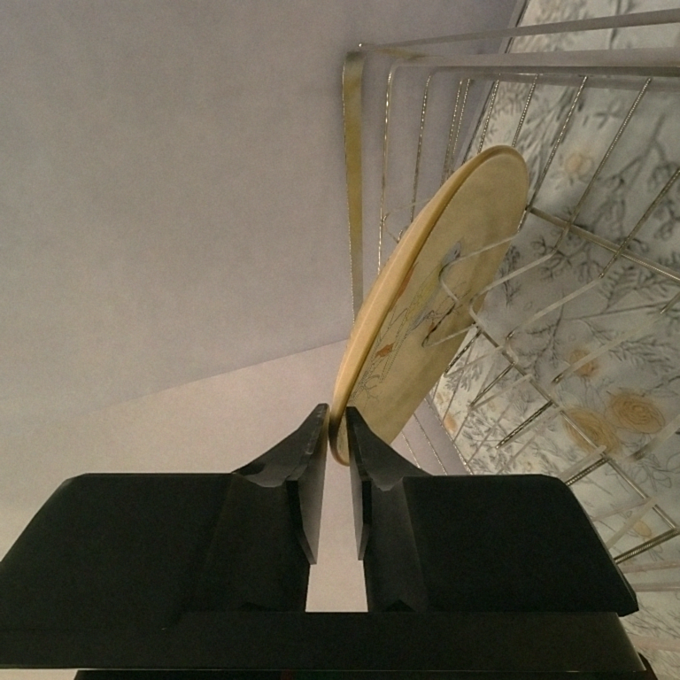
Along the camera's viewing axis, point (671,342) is 15.0 cm out.
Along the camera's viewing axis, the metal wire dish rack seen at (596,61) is 8.6 cm out.
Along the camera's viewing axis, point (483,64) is 12.3 cm out.
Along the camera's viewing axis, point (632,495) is 19.1 cm out.
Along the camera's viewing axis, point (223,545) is 3.1 cm out.
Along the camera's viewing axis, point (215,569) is 2.9 cm out.
